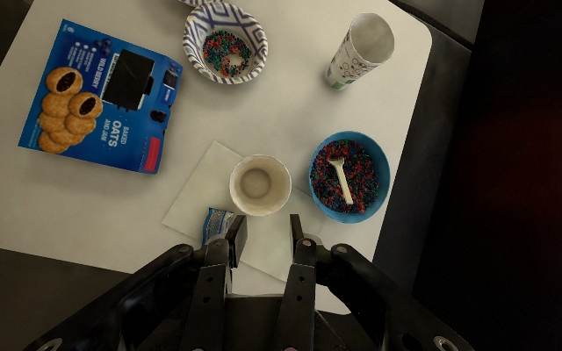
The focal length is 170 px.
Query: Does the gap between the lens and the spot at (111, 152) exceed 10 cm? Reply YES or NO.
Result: YES
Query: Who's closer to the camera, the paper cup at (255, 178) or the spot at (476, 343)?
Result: paper cup at (255, 178)
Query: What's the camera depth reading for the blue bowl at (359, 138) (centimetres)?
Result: 34
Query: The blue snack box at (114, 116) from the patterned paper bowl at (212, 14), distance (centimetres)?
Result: 25
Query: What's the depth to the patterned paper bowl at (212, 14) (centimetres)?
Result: 32
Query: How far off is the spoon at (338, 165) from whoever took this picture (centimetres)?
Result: 34
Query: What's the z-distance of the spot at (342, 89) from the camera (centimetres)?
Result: 40
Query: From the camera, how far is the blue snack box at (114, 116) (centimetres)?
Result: 27
